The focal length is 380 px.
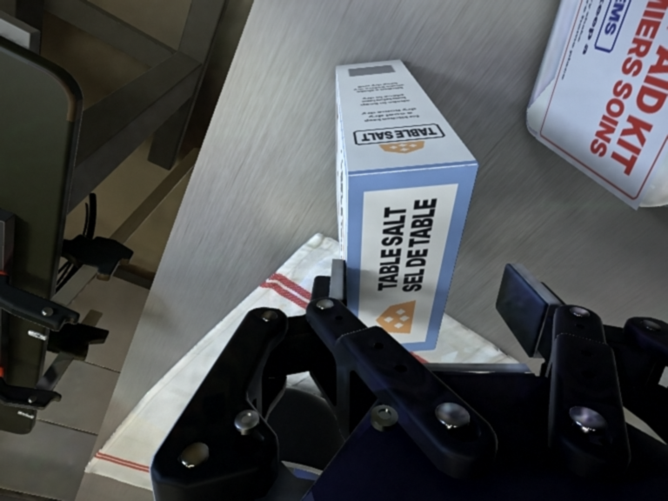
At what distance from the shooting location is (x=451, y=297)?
1.303 feet

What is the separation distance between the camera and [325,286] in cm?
14.3

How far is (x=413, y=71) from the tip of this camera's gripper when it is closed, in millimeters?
168

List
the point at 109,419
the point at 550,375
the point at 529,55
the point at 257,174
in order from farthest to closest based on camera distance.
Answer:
the point at 109,419, the point at 257,174, the point at 529,55, the point at 550,375

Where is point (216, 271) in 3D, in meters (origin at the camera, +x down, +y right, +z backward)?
(0.021, -0.119, -0.383)

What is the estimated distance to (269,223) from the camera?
34.7 cm

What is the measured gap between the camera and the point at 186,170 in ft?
1.880

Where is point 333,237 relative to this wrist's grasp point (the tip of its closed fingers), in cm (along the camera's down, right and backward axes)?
(-2.3, -3.8, -18.5)

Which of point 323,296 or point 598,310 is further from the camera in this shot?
point 598,310

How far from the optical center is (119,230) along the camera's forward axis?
434 millimetres

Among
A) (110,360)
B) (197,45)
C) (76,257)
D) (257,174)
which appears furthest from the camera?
(110,360)

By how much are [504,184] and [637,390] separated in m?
0.228

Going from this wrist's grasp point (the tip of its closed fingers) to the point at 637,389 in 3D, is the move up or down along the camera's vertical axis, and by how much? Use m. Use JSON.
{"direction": "down", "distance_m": 0.032}

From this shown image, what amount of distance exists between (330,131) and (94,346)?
1247 millimetres

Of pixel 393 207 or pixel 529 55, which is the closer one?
pixel 393 207

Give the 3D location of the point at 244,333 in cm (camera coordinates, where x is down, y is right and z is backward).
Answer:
(2.3, -2.4, -10.3)

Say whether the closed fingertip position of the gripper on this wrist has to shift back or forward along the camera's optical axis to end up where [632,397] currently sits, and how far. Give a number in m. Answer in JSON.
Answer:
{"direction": "back", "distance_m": 0.054}

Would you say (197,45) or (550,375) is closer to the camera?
(550,375)

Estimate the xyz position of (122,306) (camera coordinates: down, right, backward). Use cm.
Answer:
(19.8, -74.9, -134.6)

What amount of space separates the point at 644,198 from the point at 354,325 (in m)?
0.170

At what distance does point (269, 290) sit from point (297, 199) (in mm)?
113

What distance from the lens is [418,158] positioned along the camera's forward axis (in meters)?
0.135

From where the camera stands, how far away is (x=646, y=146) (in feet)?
0.591

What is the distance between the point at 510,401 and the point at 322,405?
0.431 m

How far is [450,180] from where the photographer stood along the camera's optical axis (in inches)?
5.18

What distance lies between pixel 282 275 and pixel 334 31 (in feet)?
0.717

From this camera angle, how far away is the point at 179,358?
0.472 metres
